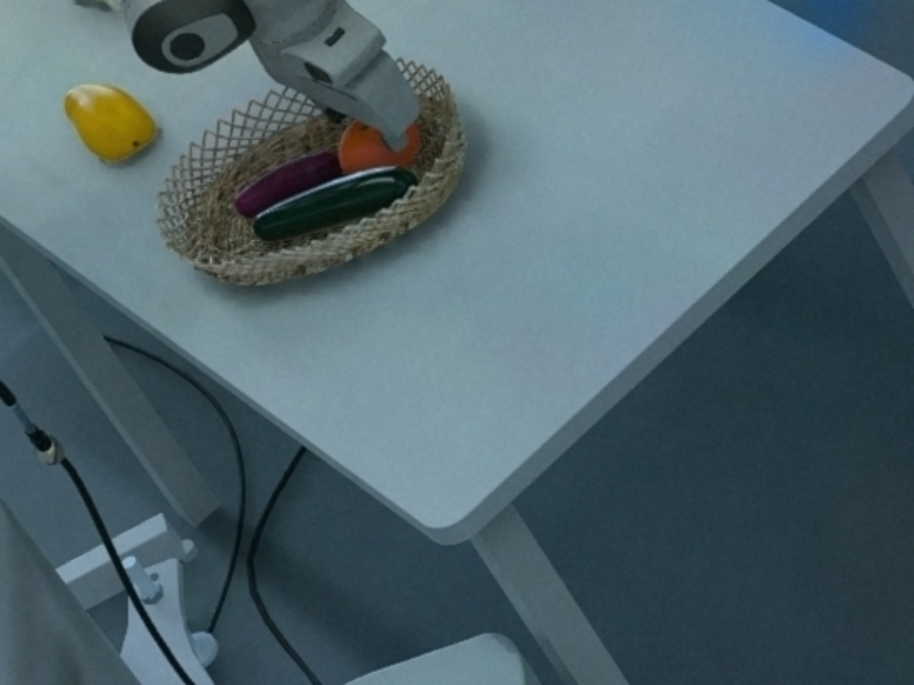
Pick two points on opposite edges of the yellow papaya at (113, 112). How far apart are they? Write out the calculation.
Physical size ~ 6.8 cm
Edge pixels: (83, 143), (131, 95)
Size in the image = sqrt((131 - 83)**2 + (143 - 95)**2) = 68 px
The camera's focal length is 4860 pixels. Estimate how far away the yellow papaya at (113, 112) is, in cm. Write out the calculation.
Distance = focal length * physical size / size in the image = 4860 * 6.8 / 68 = 486.0 cm
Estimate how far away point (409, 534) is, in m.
5.35
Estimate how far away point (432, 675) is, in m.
4.38
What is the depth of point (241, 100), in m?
4.72
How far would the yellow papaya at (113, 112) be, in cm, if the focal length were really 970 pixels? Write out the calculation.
Distance = focal length * physical size / size in the image = 970 * 6.8 / 68 = 97.0 cm
